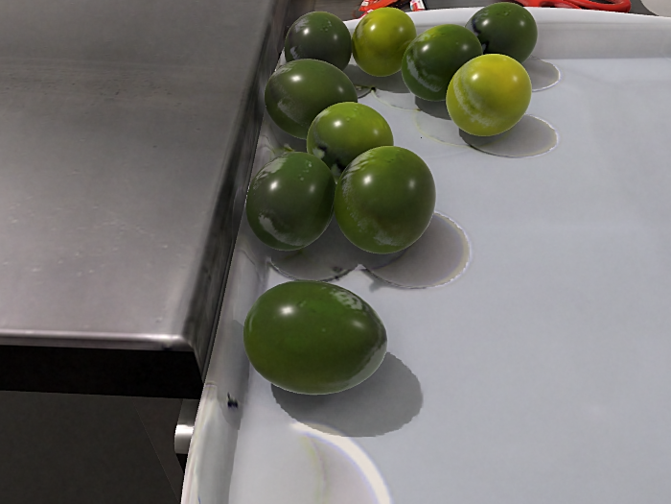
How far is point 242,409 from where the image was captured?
25.5cm

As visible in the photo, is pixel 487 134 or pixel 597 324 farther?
pixel 487 134

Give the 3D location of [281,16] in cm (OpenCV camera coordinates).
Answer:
(-4.5, -19.4, 50.5)

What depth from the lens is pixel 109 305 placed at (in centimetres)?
25.1

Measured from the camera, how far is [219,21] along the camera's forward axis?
0.450 meters

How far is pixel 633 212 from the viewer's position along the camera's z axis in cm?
34.5

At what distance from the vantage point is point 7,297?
25.5 cm

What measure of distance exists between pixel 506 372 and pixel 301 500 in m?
0.105

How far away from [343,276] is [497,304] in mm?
75

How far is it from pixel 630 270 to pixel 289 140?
21.2 centimetres

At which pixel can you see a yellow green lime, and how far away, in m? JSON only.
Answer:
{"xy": [480, 98], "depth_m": 0.368}

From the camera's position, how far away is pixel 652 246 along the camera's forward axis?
0.326 m

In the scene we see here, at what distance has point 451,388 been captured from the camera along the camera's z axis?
26.4 cm

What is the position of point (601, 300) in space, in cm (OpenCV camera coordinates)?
(12.5, 2.3, 29.9)

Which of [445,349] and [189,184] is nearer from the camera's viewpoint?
[445,349]

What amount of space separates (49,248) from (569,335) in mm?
244

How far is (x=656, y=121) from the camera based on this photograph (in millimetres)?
407

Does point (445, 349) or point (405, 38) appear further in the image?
point (405, 38)
